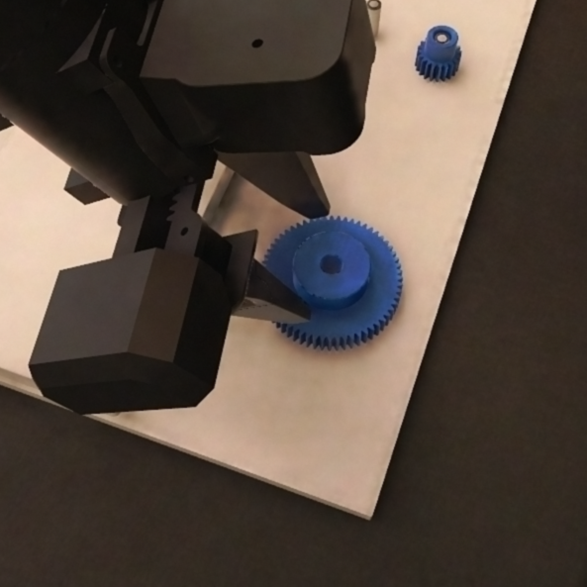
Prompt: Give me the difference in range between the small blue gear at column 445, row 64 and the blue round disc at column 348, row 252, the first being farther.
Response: 6.0 cm.

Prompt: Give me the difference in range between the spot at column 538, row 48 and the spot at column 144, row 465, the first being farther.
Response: 10.2 cm.

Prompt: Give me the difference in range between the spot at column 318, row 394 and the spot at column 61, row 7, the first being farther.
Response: 13.0 cm.

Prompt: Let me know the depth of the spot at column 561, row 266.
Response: 37.7 cm.

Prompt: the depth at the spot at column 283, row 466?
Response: 33.0 cm.

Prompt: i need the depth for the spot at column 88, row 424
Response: 34.6 cm.

